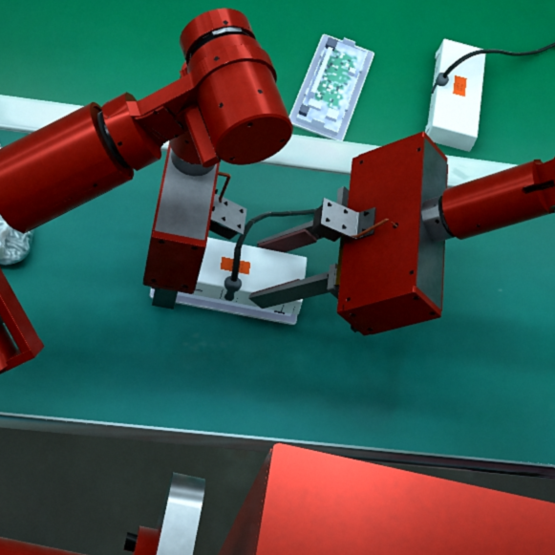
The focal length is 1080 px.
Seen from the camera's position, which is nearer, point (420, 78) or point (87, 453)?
point (420, 78)

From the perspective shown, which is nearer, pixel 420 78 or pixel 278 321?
pixel 278 321

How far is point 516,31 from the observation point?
1277 mm

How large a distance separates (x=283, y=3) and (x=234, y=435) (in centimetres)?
53.3

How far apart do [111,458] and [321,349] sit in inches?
32.07

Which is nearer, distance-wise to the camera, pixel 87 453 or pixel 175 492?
pixel 175 492

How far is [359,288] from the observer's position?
2.878ft

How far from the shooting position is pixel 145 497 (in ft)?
5.59

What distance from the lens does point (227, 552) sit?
56.4 centimetres

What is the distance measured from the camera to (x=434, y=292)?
0.87 meters

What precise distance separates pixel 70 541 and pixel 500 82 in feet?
3.08

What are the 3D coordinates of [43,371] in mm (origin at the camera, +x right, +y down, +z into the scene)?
(-204, 82, 941)

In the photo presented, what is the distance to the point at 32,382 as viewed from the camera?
3.063ft

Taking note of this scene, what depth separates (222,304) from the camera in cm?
100.6

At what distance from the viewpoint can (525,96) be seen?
4.021 feet

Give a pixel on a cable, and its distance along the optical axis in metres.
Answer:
[236,258], 0.960 metres

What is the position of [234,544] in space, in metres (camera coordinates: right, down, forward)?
(-0.022, 0.133, 0.541)

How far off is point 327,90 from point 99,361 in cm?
40.5
